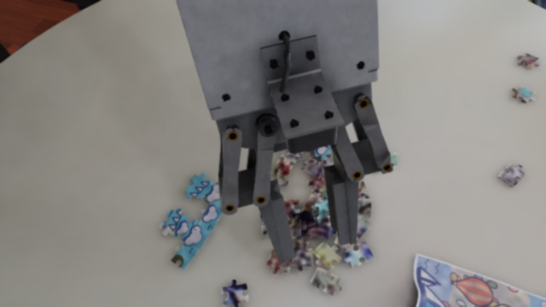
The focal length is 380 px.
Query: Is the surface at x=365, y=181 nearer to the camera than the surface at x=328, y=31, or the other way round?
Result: The surface at x=328, y=31.
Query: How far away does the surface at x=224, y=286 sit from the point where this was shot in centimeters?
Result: The surface at x=224, y=286 sits about 30.4 centimeters away.
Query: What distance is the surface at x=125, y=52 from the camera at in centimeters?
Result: The depth is 46.1 centimeters.
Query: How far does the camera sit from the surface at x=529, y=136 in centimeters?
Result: It's about 35.9 centimeters away.
